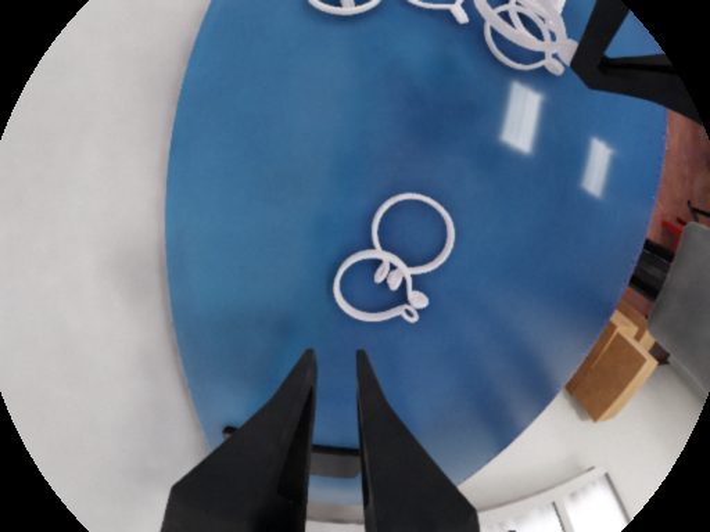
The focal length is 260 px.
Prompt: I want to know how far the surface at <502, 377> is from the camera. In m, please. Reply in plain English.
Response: It's roughly 0.195 metres from the lens.

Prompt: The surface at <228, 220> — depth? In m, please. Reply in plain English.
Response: Its depth is about 0.140 metres.

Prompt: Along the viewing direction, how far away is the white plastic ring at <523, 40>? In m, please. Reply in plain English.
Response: I'd estimate 0.055 metres.

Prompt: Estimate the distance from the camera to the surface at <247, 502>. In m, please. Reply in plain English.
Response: Approximately 0.032 metres.

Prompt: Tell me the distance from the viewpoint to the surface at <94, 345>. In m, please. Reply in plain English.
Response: Maybe 0.087 metres.

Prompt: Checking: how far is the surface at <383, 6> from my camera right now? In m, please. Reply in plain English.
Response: Around 0.090 metres.

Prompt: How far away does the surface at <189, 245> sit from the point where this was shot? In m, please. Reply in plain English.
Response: Around 0.145 metres.

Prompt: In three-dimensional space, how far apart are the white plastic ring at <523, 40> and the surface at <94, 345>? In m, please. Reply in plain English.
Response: The distance is about 0.245 metres.

